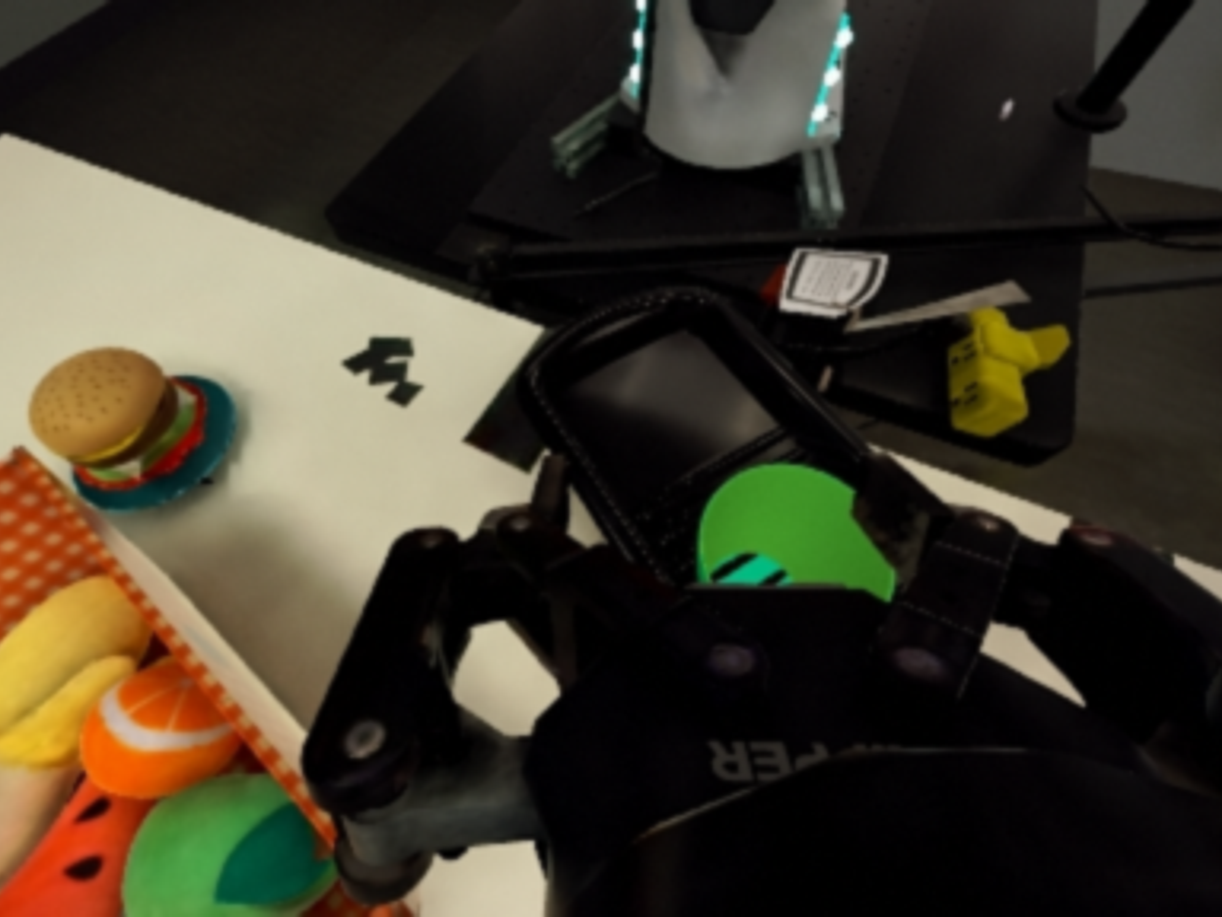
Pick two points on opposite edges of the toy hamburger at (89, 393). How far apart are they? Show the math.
Physical size ≈ 5.5 cm
Opposite edges: (59, 363), (129, 434)
Size in pixels = sqrt((129 - 59)^2 + (434 - 363)^2) = 100 px
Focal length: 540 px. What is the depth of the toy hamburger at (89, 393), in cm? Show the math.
Distance from the camera = focal length * physical size / size in pixels = 540 * 5.5 / 100 = 29.7 cm
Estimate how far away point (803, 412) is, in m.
0.314
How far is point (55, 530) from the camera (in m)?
0.258
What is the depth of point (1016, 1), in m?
0.598
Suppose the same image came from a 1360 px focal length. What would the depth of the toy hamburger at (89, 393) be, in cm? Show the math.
Distance from the camera = focal length * physical size / size in pixels = 1360 * 5.5 / 100 = 74.8 cm
